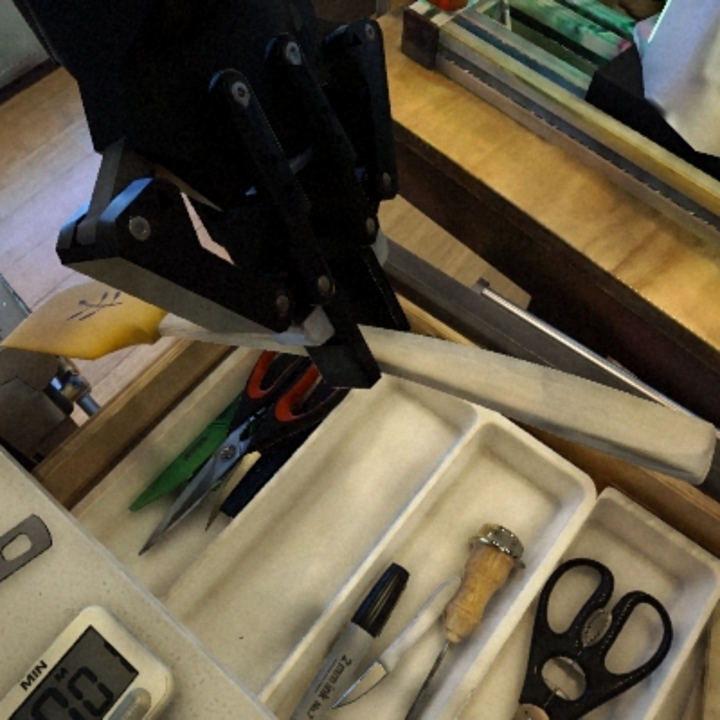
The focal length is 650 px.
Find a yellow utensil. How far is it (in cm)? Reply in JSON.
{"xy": [650, 436], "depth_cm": 17.9}
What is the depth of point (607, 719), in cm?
43.3
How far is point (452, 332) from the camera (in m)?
0.486
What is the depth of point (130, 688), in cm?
29.5
